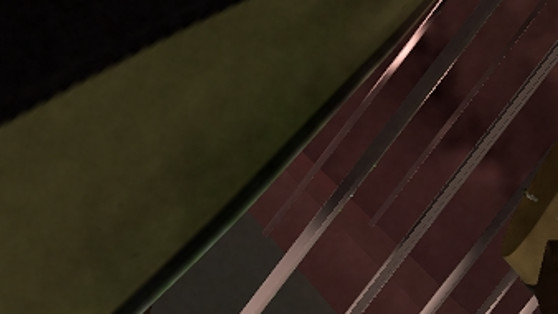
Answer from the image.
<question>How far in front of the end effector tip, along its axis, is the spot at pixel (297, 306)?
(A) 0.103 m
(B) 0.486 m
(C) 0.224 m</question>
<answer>(C) 0.224 m</answer>
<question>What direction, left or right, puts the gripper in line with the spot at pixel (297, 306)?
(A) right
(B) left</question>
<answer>(B) left</answer>
